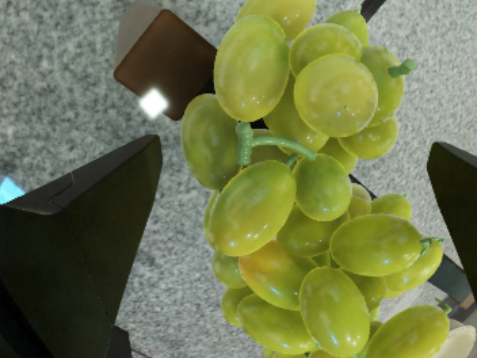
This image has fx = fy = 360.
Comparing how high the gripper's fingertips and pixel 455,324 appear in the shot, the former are higher.
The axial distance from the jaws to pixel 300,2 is 2.3 centimetres.
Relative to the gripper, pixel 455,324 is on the right.
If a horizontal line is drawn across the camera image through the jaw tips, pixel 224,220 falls below it.
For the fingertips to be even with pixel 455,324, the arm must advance 7.0 centimetres.
